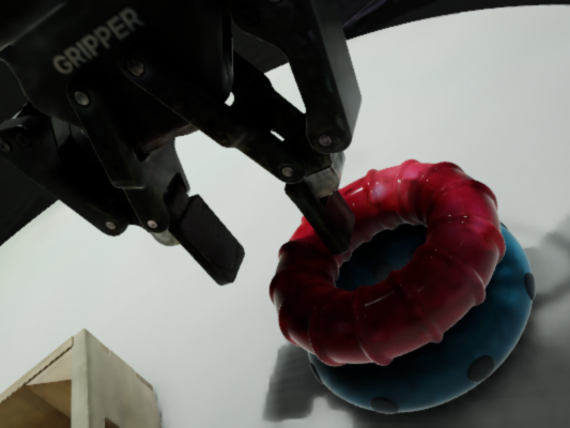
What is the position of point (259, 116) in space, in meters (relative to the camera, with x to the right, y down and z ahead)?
(-0.009, -0.036, 0.199)

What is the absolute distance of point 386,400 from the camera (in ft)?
0.618

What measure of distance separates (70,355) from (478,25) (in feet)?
1.190

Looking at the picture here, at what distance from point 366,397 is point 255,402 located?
0.075 m

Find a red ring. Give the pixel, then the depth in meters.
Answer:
(462, 266), 0.170 meters

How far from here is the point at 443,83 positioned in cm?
37.7

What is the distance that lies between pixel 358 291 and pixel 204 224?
8.2cm

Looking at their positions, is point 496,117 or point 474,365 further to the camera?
point 496,117

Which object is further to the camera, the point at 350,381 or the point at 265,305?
the point at 265,305

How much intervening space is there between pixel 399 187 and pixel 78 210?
5.11 inches

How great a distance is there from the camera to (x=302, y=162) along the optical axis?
18.3cm

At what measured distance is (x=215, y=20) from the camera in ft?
0.527

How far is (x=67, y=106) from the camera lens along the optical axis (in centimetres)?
19.1

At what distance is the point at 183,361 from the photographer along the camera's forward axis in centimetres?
30.8

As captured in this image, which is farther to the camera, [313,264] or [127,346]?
[127,346]

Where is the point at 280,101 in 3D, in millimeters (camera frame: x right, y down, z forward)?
(-1, -40, 194)

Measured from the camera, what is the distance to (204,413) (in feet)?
0.871

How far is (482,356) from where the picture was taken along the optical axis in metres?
0.179
